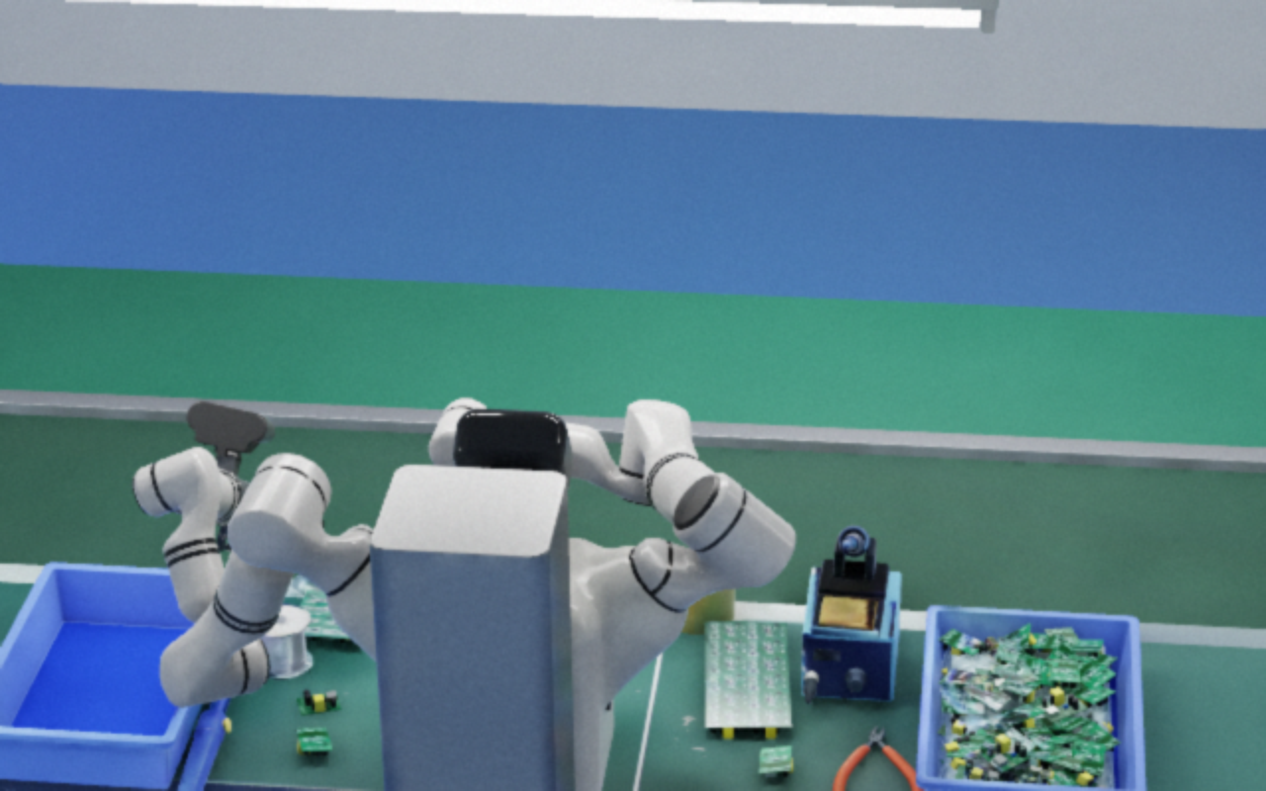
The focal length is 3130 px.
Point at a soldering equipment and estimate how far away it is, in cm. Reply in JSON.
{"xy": [835, 617], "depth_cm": 366.2}
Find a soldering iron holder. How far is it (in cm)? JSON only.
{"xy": [847, 576], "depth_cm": 373.5}
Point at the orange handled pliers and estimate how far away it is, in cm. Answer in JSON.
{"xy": [901, 764], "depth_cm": 356.7}
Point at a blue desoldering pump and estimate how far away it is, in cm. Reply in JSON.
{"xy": [208, 720], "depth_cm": 361.3}
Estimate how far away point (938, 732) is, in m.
3.569
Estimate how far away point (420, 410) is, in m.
4.305
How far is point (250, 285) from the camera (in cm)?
465.0
